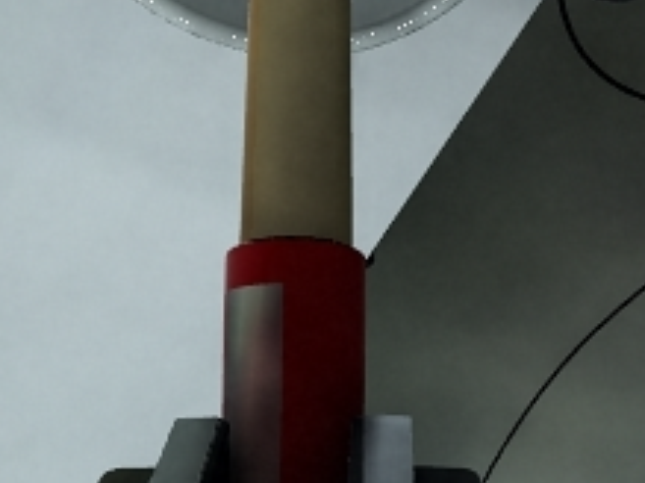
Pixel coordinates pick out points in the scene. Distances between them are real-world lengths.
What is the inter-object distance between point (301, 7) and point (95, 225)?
0.22 meters

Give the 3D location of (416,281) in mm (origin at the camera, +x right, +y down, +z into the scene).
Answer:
(134, 58, 1293)

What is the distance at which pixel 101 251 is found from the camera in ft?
1.04

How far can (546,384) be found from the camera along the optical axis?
141.0 centimetres

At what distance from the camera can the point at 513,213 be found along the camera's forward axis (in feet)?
3.98

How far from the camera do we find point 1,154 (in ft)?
0.97

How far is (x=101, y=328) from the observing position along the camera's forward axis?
0.34 metres

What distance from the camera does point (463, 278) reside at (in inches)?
50.67

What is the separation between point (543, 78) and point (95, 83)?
0.89 metres

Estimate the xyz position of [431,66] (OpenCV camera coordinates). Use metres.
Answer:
(0.032, -0.050, 0.271)

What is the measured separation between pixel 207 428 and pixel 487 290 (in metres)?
1.23

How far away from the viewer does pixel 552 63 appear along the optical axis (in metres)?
1.08

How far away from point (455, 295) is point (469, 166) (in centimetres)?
22.1

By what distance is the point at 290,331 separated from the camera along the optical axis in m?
0.10

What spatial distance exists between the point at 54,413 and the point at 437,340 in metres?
1.03

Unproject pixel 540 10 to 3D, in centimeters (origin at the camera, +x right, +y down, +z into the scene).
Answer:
(24.4, -25.5, 103.9)

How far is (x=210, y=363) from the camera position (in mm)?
351
